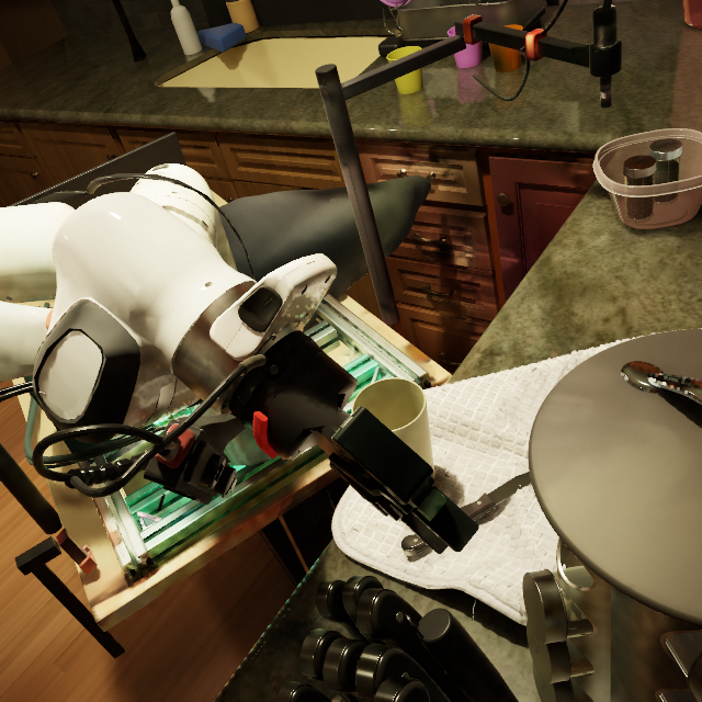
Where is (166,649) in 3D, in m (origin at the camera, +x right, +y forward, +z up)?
(-0.460, 1.763, -0.744)

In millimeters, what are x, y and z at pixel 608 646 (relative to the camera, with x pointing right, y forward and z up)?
(162, 447, -187)

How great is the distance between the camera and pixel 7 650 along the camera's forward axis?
6.153 ft

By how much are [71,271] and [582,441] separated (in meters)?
0.355

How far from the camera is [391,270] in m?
1.887

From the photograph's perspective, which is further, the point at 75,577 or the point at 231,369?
the point at 75,577

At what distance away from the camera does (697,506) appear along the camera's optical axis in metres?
0.306

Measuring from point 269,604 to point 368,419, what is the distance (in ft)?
4.951

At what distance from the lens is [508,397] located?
819 millimetres

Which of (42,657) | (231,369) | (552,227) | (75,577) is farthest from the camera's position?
(75,577)

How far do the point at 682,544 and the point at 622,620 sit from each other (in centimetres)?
6.7

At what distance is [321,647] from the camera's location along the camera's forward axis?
355 mm

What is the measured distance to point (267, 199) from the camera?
125.5 centimetres

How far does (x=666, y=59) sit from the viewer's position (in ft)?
4.829

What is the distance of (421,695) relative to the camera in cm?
29.8

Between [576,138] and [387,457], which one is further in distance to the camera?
[576,138]

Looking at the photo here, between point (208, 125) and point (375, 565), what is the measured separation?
1487 millimetres
